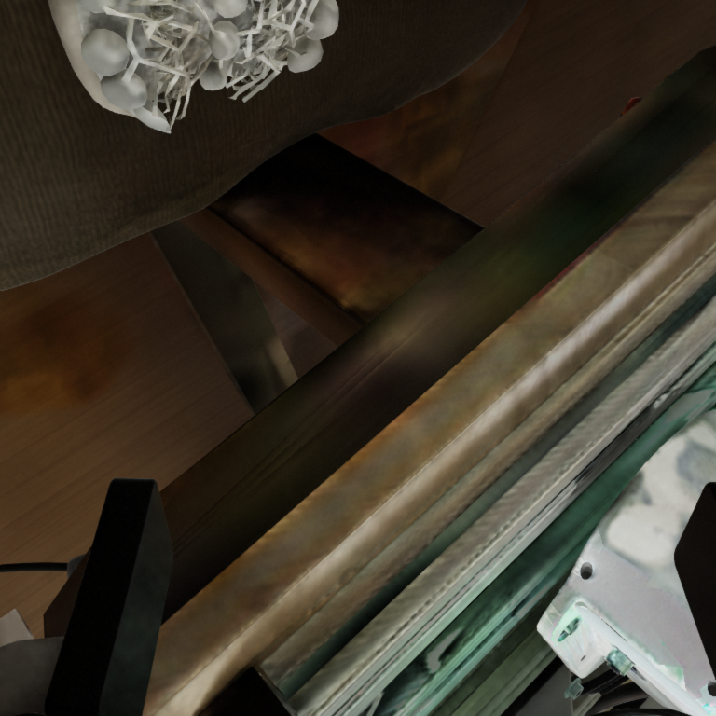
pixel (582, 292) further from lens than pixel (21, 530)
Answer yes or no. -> no
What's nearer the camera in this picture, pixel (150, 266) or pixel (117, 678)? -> pixel (117, 678)
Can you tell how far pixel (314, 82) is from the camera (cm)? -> ~52.2 cm
